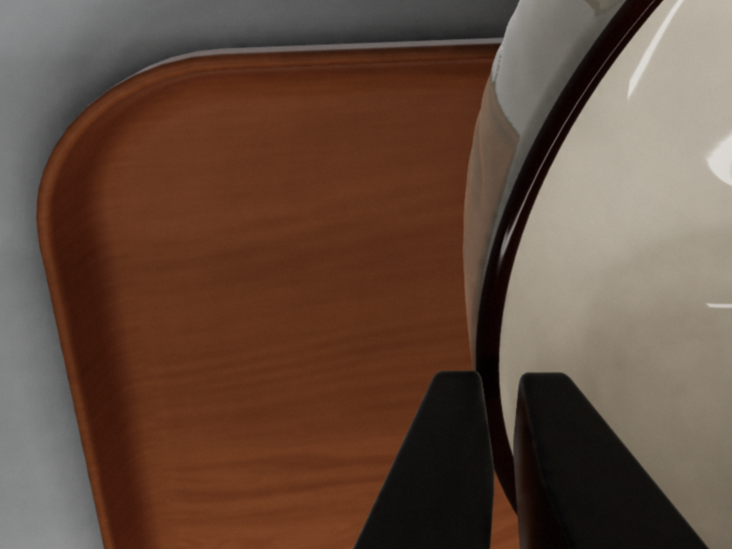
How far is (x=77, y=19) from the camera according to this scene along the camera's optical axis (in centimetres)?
16.6

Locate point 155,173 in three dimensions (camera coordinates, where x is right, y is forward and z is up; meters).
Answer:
(-0.037, 0.180, 0.018)

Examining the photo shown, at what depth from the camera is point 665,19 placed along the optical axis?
0.445 ft

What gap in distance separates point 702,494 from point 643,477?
7.4cm

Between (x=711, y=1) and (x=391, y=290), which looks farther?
(x=391, y=290)

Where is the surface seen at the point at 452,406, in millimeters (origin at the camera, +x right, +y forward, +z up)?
(7, 85, -11)

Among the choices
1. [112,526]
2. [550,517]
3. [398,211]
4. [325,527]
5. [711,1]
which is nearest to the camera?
[550,517]

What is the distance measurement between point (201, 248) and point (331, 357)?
0.126ft

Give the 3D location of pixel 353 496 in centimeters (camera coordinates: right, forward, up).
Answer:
(-0.3, 24.1, -5.2)

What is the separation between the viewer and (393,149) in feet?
0.602

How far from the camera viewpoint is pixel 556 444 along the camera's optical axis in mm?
80

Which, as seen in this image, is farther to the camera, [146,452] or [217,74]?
[146,452]

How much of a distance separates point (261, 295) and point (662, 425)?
0.084 meters

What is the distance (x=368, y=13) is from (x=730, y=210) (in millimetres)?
67

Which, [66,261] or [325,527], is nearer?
[66,261]

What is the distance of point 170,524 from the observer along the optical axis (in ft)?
0.780

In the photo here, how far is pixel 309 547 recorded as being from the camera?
0.250m

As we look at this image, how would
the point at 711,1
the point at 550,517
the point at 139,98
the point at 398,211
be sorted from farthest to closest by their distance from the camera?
the point at 398,211 → the point at 139,98 → the point at 711,1 → the point at 550,517

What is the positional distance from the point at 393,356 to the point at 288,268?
0.108 ft

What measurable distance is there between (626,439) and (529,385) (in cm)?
6.1

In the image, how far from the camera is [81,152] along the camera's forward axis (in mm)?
168

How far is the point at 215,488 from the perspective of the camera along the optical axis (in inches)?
9.15

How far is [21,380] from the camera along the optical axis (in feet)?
0.692
